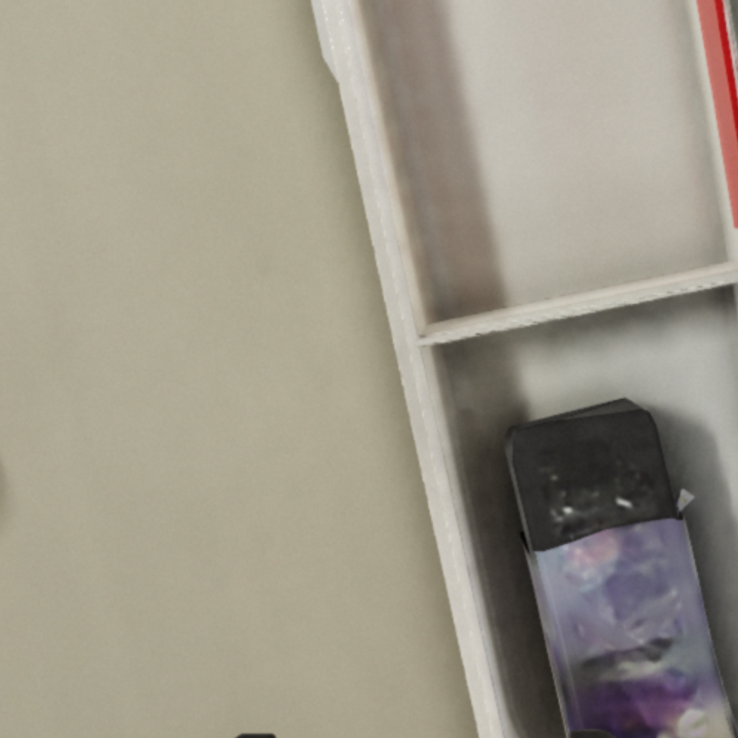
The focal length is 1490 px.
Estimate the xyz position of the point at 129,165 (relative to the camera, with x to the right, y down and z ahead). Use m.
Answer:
(-0.027, -0.023, 0.171)

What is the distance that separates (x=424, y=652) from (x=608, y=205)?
0.056 metres

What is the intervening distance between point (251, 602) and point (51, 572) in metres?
0.024

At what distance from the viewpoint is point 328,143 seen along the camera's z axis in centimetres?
17.0

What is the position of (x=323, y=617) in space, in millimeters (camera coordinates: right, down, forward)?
(-5, 29, 174)

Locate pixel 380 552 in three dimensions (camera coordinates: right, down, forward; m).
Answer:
(0.001, 0.021, 0.173)

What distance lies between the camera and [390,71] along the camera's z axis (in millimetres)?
167

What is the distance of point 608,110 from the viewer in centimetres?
16.6

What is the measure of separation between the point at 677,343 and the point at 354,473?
0.131 feet

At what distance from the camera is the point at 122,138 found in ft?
0.561

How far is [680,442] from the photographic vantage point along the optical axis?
16.9cm

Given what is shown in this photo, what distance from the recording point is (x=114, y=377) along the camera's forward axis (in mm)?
173

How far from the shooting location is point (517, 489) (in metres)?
0.157

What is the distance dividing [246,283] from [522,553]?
4.4 centimetres

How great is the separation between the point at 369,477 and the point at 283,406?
0.013m

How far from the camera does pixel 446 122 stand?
0.167 metres

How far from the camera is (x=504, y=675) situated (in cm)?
17.0
